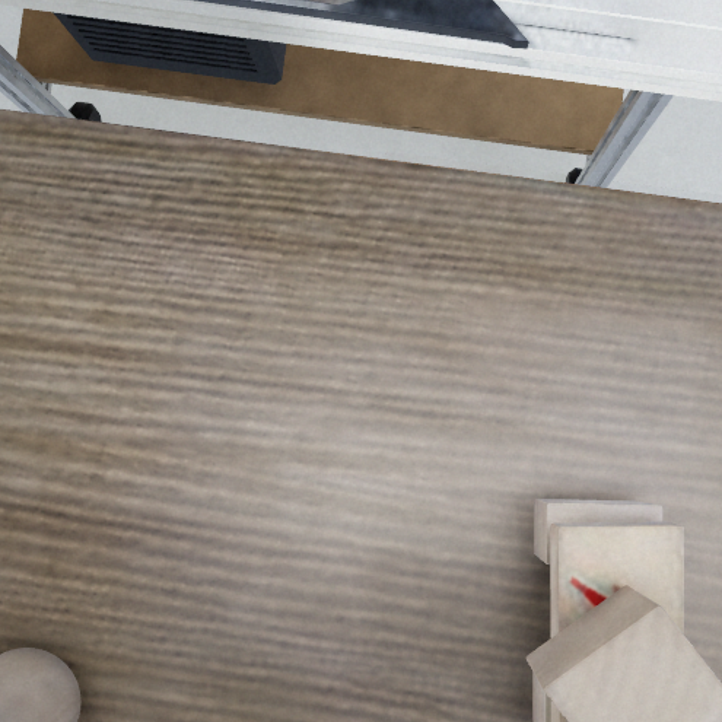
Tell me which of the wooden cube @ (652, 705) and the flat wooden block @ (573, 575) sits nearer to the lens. wooden cube
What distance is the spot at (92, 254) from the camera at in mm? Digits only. 288
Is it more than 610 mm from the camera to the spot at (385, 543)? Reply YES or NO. NO
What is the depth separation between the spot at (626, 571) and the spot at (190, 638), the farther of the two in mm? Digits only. 49
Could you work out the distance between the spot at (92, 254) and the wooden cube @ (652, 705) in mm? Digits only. 189
